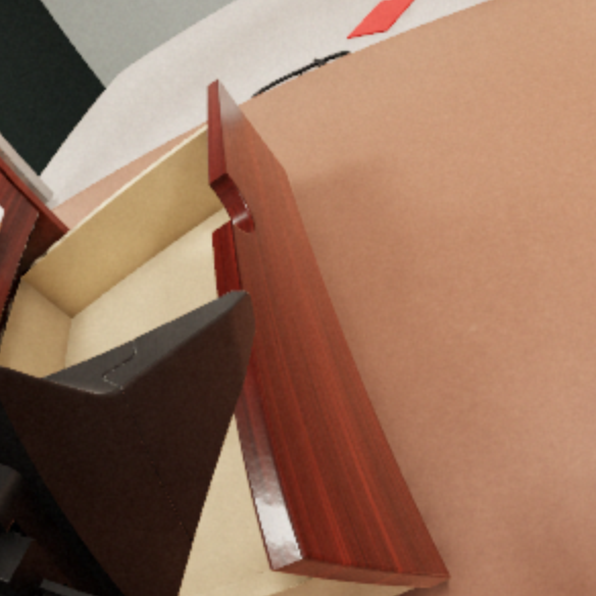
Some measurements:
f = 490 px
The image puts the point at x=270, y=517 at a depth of 11.4 cm.
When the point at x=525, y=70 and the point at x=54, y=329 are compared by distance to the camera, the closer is the point at x=525, y=70.
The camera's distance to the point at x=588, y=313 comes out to 20.1 cm.
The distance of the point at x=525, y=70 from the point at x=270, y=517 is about 35.9 cm.
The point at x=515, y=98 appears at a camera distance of 31.1 cm.
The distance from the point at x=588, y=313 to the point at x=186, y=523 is 19.6 cm.
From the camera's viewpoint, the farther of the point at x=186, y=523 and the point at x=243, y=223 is the point at x=243, y=223.
